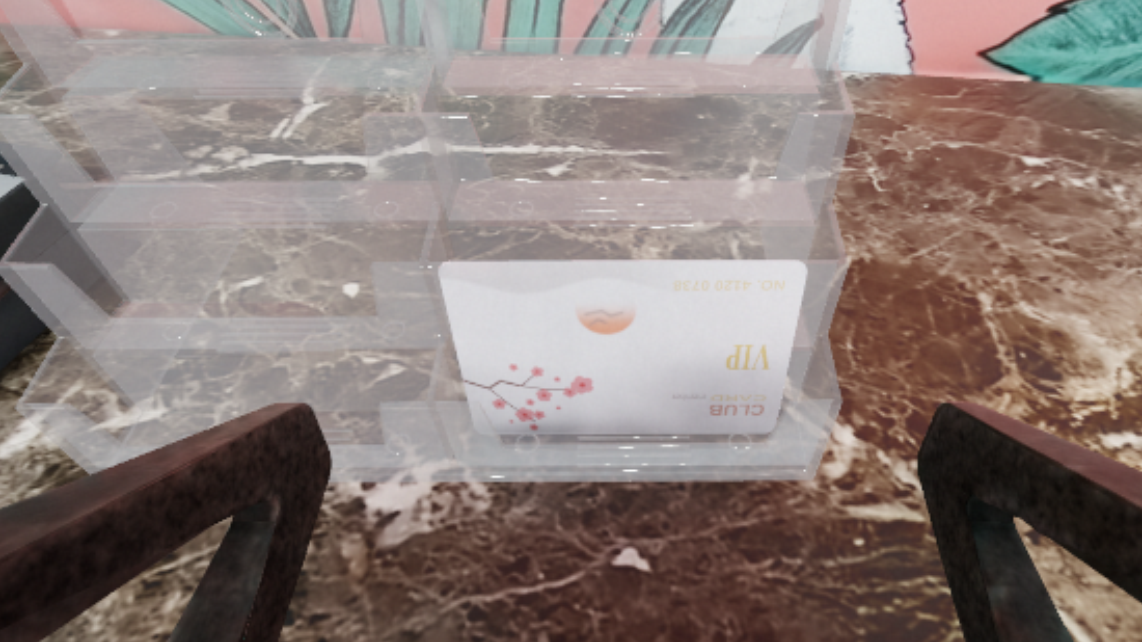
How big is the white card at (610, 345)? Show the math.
Real size ≈ 8.6 cm
Opposite edges: (454, 345), (793, 345)
Apparent size = 793 - 454 = 339 px
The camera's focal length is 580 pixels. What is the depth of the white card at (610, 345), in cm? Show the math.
Distance = focal length × real size / apparent size = 580 × 8.6 / 339 = 14.7 cm
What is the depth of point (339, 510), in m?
0.16
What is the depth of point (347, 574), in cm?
14.7
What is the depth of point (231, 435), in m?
0.07
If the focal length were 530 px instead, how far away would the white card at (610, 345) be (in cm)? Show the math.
Distance = focal length × real size / apparent size = 530 × 8.6 / 339 = 13.4 cm
